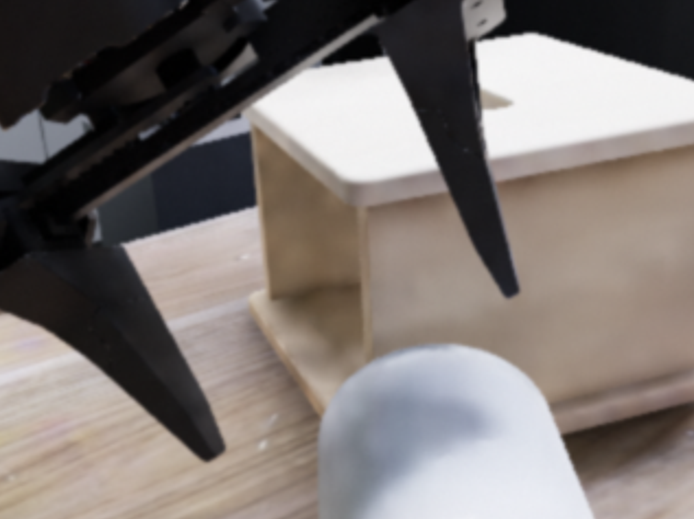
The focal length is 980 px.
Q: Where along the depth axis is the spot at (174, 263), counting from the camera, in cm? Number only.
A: 53
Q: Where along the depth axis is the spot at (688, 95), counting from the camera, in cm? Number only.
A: 36
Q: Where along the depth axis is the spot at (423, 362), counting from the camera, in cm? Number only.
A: 28
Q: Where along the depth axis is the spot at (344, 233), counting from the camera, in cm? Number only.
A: 46
